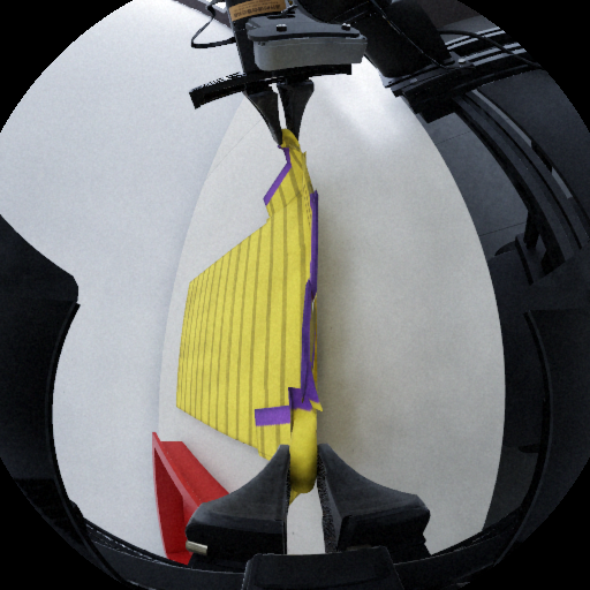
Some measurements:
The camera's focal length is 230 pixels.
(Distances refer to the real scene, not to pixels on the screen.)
The point at (x=264, y=280) and the point at (x=252, y=197) are 19 centimeters apart.
Measured from the camera, the closer of the point at (x=252, y=197) and the point at (x=264, y=280) is the point at (x=264, y=280).
The distance from the camera to the point at (x=399, y=379) is 14 centimeters.
As the crow flies, the point at (x=237, y=396) to the point at (x=399, y=379) is 19 centimeters.
The depth of the point at (x=135, y=106) is 56 centimeters.
The point at (x=237, y=396) appears at a camera distance of 25 centimeters.
In this photo, of the point at (x=447, y=409) and the point at (x=160, y=500), the one closer to the camera is the point at (x=447, y=409).
